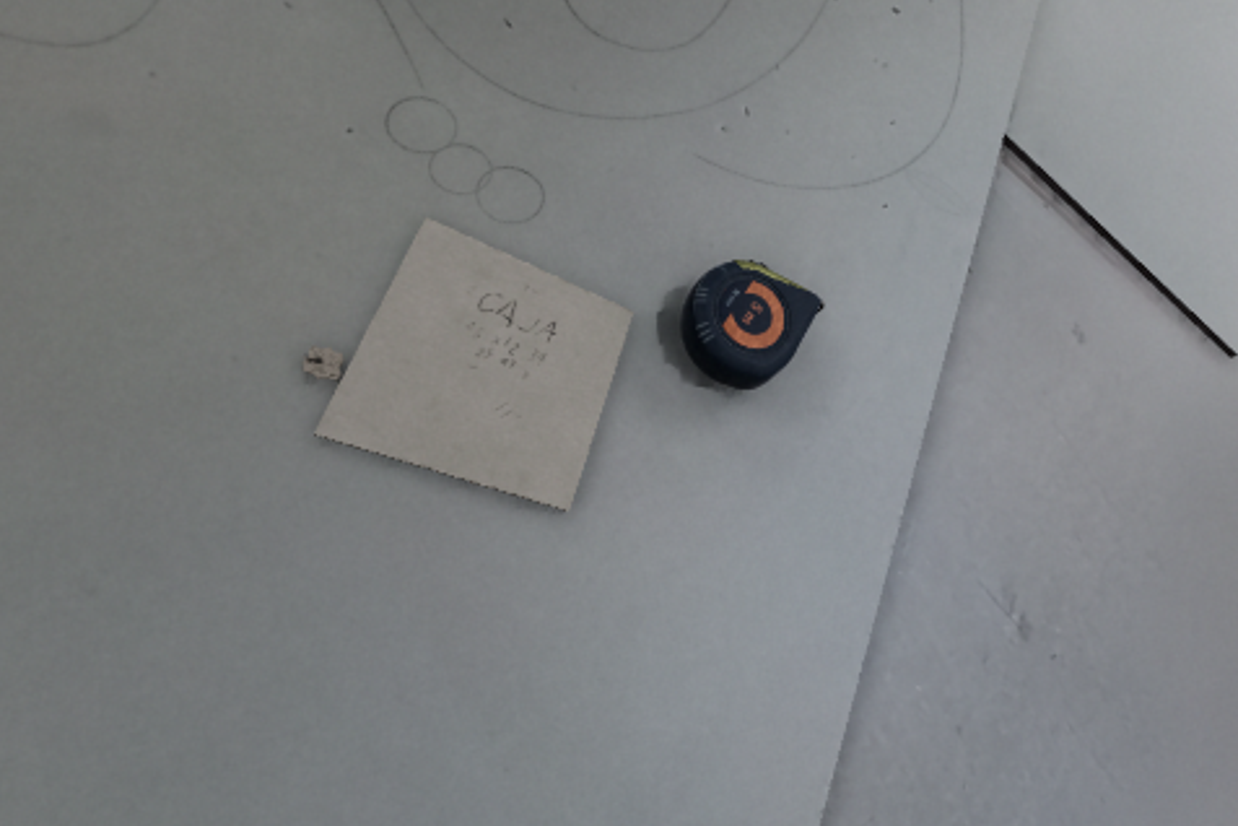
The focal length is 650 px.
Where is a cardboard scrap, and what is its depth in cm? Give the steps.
Position in the image: (515, 331)
Edges: (441, 472), (513, 257)
Size in pixels = √((513 − 441)² + (472 − 257)²) = 227 px
Actual size ≈ 11.9 cm
Depth = focal length × actual size / size in pixels = 650 × 11.9 / 227 = 34.1 cm
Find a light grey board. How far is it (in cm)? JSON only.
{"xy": [1195, 164], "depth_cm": 56.0}
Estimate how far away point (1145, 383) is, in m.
0.505
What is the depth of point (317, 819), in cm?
27.4
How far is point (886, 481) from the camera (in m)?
0.397
